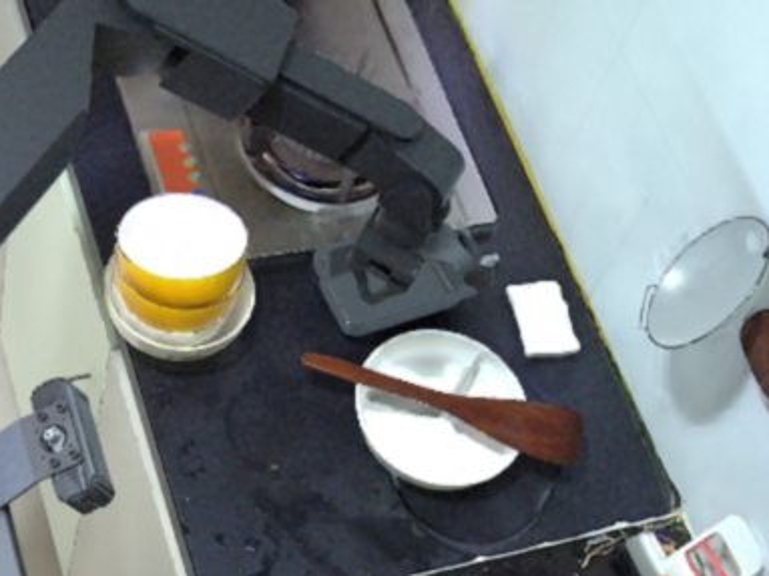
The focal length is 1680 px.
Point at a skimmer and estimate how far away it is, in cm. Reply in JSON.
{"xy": [691, 304], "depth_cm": 172.2}
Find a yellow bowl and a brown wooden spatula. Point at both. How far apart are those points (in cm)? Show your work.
Yellow bowl: at (165, 265), depth ≈ 178.0 cm
Brown wooden spatula: at (543, 428), depth ≈ 184.5 cm
Offset in the image plane ≈ 43.9 cm
Depth offset = 184.5 − 178.0 = 6.5 cm
Distance = √(offset in the image plane² + depth offset²) = √(43.9² + 6.5²) = 44.4 cm
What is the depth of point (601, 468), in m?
1.896
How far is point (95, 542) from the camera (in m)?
2.121
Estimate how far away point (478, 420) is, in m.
1.828
